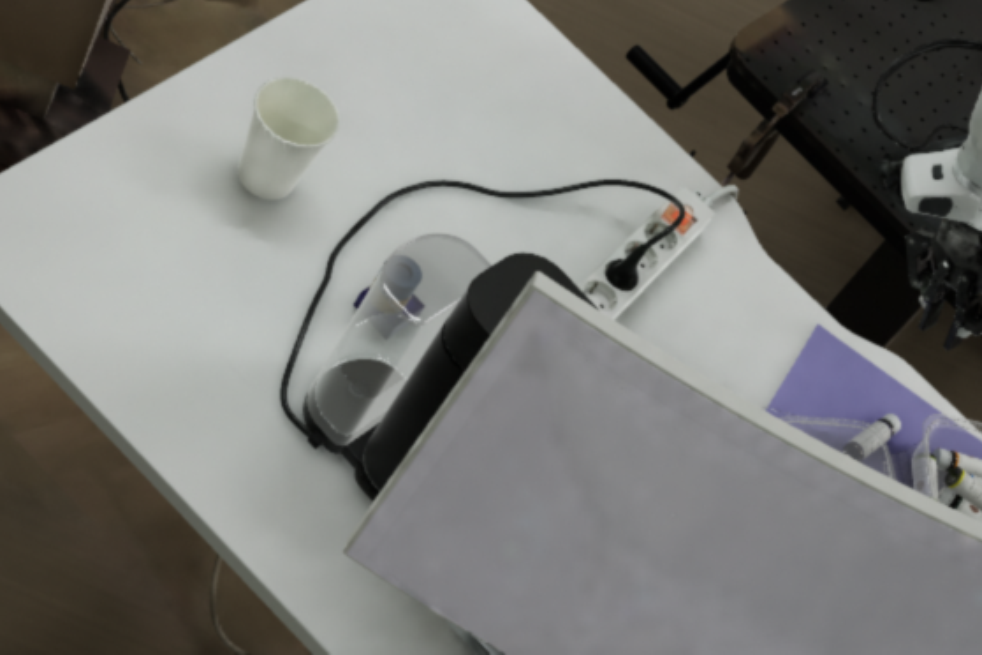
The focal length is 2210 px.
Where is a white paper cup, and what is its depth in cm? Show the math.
Pixel: (291, 136)
Endpoints: (241, 182), (318, 86)
Span in pixels = √((318 - 241)² + (182 - 86)²) = 123 px
Physical span ≈ 12.7 cm
Depth = focal length · physical span / span in pixels = 2210 · 12.7 / 123 = 228.2 cm
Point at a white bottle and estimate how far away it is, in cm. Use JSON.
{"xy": [965, 483], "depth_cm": 232.1}
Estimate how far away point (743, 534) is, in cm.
167.1
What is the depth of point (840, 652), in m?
1.72
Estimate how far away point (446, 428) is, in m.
1.75
